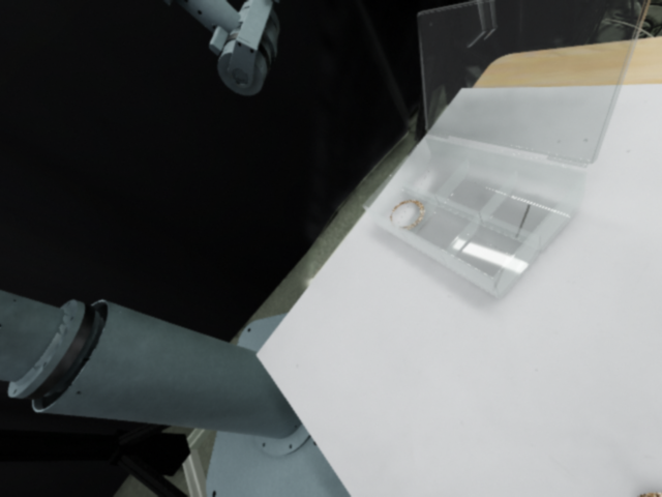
Which lies at the greater depth: pixel x=523, y=309 or the translucent divided box located at x=472, y=198? Answer: The translucent divided box located at x=472, y=198
How far back from the lens is pixel x=467, y=485? Answer: 21.5 cm
Compared with pixel x=106, y=393, is pixel x=279, y=397 farther from the camera? (yes/no) Answer: Yes
Pixel x=469, y=391 is how far from the camera? Answer: 24.4 cm
